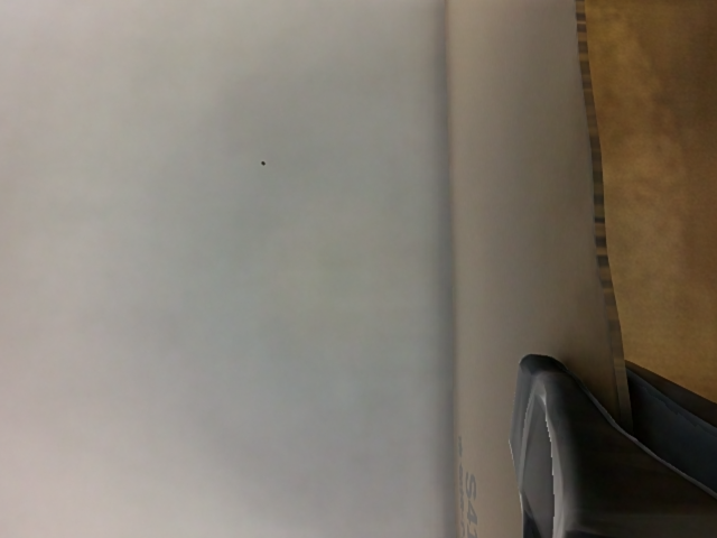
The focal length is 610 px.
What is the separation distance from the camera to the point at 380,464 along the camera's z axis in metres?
0.213

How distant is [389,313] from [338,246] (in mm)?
32

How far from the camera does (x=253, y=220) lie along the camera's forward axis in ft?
0.762

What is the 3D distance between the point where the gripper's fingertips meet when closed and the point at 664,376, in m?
0.124

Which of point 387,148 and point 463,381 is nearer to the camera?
point 463,381

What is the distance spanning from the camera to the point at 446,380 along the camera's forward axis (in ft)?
0.729

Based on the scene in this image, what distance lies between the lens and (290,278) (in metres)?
0.227

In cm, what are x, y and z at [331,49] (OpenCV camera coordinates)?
(-1.1, -9.1, 25.4)

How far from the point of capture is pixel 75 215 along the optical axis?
228mm

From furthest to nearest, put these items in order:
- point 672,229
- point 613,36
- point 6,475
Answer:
point 613,36, point 672,229, point 6,475

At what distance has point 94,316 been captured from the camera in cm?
21.8

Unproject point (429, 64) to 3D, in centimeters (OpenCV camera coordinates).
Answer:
(2.9, -8.5, 25.5)

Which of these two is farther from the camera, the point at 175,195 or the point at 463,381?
the point at 175,195

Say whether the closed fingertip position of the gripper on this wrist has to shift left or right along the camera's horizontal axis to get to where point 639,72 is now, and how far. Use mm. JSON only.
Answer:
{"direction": "right", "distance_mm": 75}

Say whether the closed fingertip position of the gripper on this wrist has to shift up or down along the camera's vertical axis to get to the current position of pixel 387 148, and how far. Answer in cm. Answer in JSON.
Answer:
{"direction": "up", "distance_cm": 7.2}

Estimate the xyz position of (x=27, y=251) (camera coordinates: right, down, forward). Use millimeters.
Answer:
(-123, -6, 223)

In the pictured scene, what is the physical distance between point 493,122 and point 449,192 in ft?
0.221

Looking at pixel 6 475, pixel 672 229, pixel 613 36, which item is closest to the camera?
pixel 6 475

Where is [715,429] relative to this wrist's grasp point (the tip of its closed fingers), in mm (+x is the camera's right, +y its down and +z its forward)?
(8, -3, -39)

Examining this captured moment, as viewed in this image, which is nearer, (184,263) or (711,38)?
(184,263)

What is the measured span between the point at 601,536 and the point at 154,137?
22.4 centimetres

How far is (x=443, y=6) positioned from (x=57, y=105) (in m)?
0.164

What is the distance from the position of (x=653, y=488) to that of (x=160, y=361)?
0.181m

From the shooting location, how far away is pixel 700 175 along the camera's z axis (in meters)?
0.246

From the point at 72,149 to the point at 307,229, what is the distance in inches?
3.83

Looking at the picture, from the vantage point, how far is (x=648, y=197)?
0.242m

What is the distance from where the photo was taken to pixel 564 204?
4.64 inches
